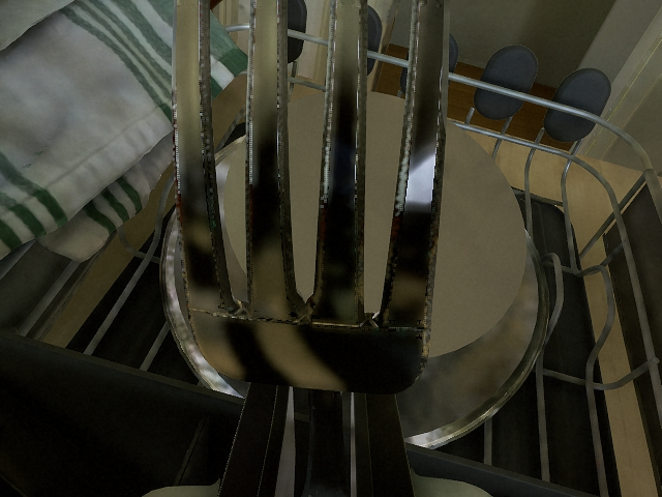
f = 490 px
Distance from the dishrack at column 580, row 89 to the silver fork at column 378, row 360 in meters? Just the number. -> 0.392
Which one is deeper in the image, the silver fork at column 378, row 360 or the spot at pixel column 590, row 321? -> spot at pixel column 590, row 321
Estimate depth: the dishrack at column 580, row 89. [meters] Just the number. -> 0.374
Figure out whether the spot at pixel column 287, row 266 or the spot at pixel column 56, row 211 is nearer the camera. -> spot at pixel column 287, row 266
